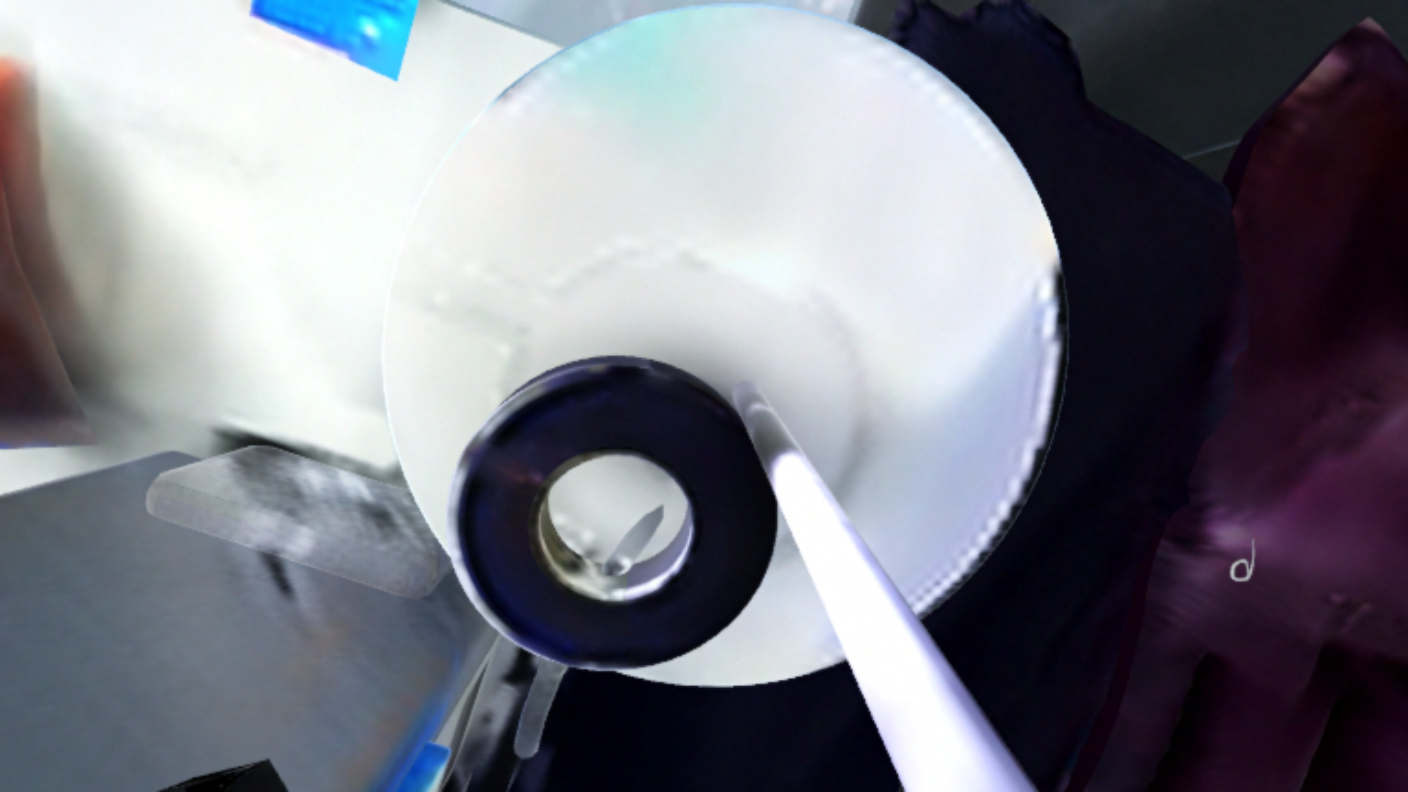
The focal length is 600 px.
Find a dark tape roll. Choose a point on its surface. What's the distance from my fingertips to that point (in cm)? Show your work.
Where the fingertips would meet: at (612, 651), depth ≈ 11.4 cm
Dark tape roll: at (523, 558), depth ≈ 15.7 cm
Forward = object depth - fingertip depth = 15.7 - 11.4 = 4.3 cm
Right of the fingertips ≈ -3.0 cm
Down from the fingertips ≈ -0.6 cm
Straight-line distance = sqrt(forward^2 + right^2 + down^2) = sqrt(4.3^2 + (-3.0)^2 + (-0.6)^2) = 5.3 cm
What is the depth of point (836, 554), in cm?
6.7
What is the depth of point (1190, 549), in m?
0.26
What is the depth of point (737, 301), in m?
0.17
